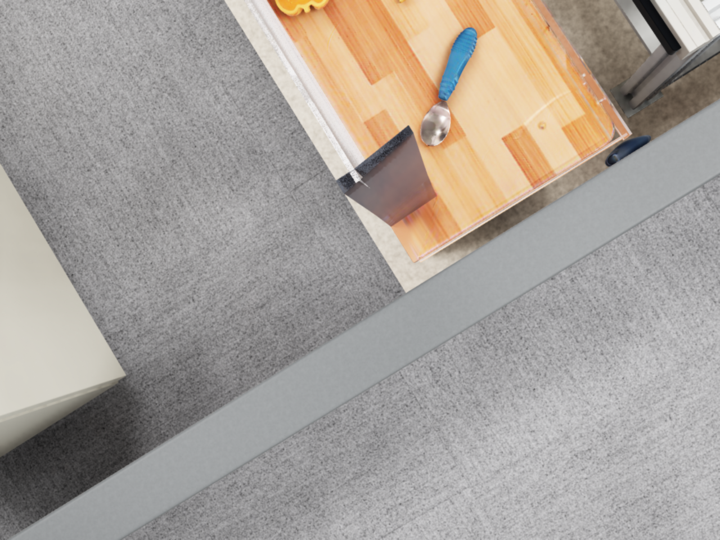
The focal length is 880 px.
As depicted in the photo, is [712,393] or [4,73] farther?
[4,73]

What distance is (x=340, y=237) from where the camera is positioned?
153.8 centimetres

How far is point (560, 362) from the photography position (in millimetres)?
1497

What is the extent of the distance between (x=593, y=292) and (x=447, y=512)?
455 millimetres

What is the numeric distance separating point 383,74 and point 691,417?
0.85m

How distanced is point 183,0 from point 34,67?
0.30 metres

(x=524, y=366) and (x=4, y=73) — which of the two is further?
(x=4, y=73)

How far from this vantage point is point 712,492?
1.47 metres

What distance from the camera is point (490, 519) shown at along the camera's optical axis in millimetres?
1510

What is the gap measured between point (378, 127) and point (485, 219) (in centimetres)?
16.0

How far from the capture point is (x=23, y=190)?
1.60 meters

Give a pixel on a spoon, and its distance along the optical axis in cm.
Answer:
(439, 113), 98.9 cm

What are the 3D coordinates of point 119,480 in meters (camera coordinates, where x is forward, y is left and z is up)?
(0.811, 0.222, -0.194)

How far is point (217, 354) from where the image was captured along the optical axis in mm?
1563

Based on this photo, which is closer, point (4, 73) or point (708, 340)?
point (708, 340)

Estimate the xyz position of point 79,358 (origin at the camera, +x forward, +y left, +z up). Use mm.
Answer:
(1405, 449, -142)

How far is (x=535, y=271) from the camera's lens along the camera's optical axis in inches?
30.27

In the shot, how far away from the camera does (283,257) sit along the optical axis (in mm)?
1550
